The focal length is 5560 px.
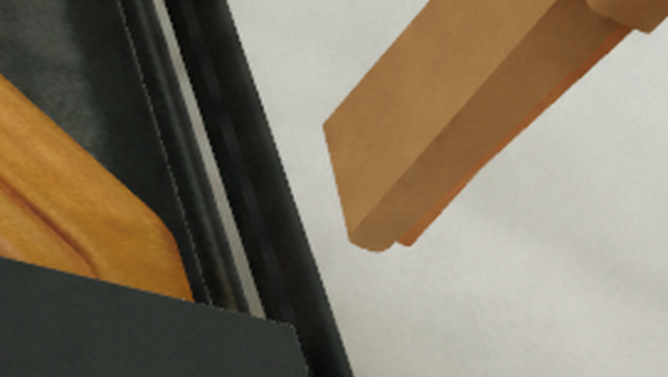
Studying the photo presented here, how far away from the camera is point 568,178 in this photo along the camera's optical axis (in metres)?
0.605

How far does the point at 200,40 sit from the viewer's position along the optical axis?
56.6cm

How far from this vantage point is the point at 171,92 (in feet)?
1.873

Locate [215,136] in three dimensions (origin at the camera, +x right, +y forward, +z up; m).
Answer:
(-0.012, 0.553, 0.005)

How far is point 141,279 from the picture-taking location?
53.1 cm

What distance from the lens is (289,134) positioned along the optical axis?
1.926ft

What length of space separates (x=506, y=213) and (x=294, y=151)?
0.082ft

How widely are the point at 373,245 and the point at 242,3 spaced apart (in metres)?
0.128

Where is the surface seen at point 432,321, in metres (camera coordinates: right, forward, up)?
(0.010, 0.567, -0.014)

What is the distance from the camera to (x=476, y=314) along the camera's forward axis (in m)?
0.572

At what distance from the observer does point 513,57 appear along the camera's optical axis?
46.7 cm

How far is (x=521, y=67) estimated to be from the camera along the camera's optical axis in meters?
0.469

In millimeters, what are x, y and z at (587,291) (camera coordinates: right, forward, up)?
(27, 586, -11)

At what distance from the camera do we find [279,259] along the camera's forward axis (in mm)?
535
